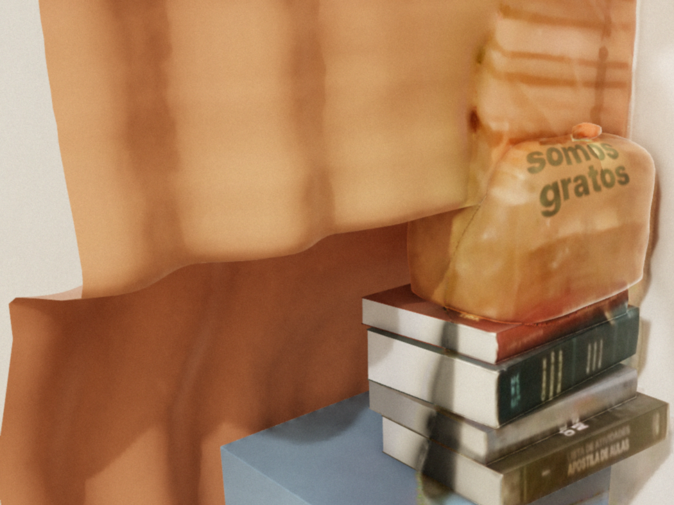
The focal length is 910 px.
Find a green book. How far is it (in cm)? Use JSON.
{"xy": [551, 366], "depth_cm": 87.1}
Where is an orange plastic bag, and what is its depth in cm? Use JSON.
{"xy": [552, 224], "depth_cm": 82.0}
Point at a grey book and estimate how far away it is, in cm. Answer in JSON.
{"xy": [402, 409], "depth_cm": 90.6}
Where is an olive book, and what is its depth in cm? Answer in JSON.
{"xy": [603, 432], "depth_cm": 89.0}
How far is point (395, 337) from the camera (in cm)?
89.7
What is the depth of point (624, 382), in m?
0.943
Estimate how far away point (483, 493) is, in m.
0.839
